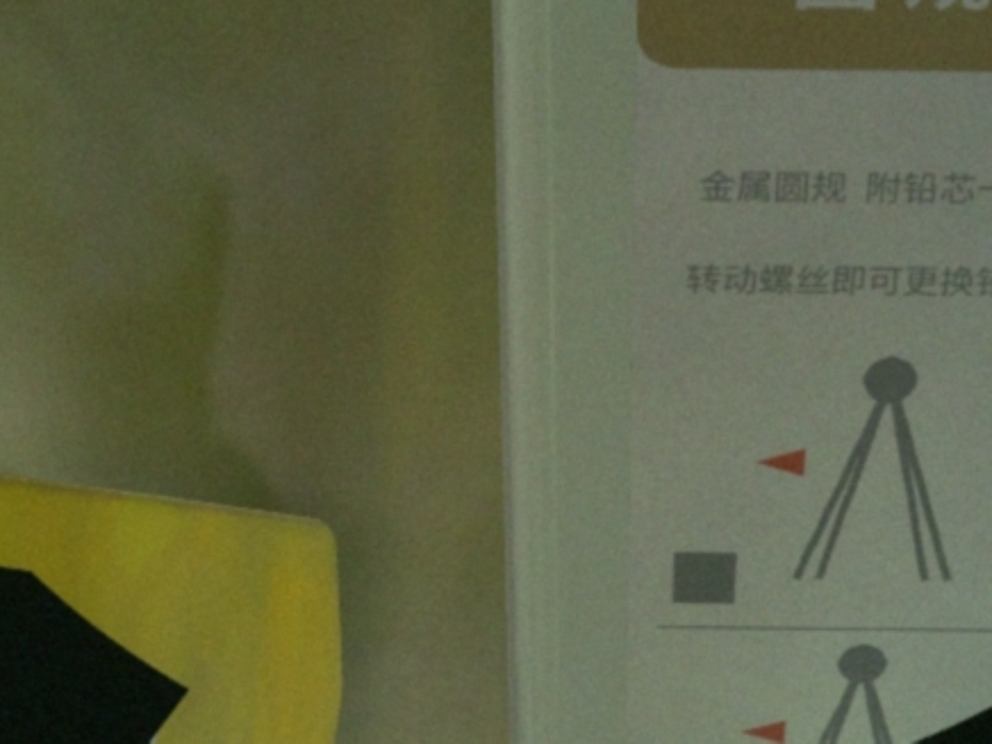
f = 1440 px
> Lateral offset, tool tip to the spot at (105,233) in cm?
4.8 left
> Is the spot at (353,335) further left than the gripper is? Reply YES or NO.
YES
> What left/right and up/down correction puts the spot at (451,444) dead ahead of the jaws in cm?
2.5 left, then 0.9 up
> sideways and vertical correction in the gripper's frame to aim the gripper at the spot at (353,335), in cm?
3.2 left, then 1.8 up
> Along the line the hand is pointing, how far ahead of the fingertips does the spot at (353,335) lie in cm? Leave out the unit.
0.7
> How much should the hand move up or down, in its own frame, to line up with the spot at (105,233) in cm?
2.6 up
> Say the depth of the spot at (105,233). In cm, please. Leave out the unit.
9.9
